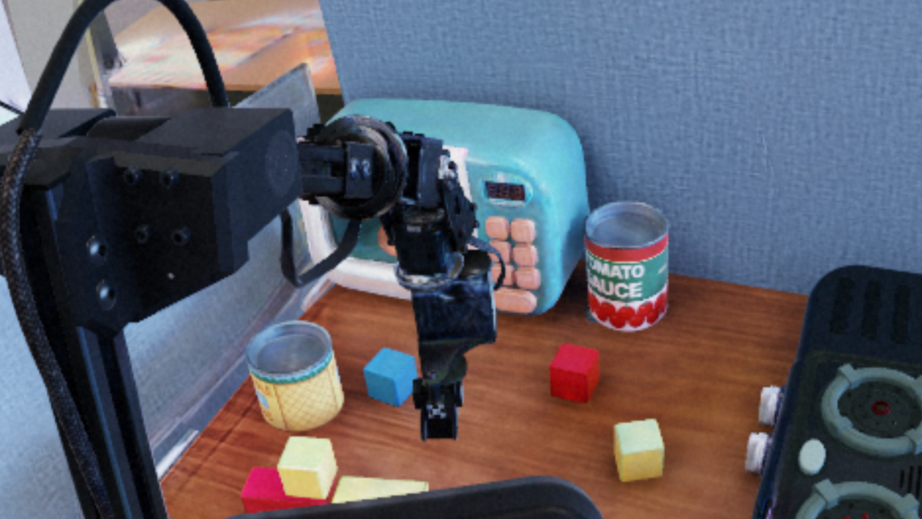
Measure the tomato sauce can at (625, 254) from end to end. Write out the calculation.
Real size ~ 10.5 cm
Endpoints: (625, 201), (625, 331)
Apparent size = 331 - 201 = 130 px
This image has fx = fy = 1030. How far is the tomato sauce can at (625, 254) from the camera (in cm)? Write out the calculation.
Distance from the camera = focal length * real size / apparent size = 1030 * 10.5 / 130 = 83.2 cm
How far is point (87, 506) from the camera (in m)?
0.314
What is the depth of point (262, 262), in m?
1.062
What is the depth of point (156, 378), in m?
0.951
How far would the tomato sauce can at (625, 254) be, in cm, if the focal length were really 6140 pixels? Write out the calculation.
Distance from the camera = focal length * real size / apparent size = 6140 * 10.5 / 130 = 495.9 cm
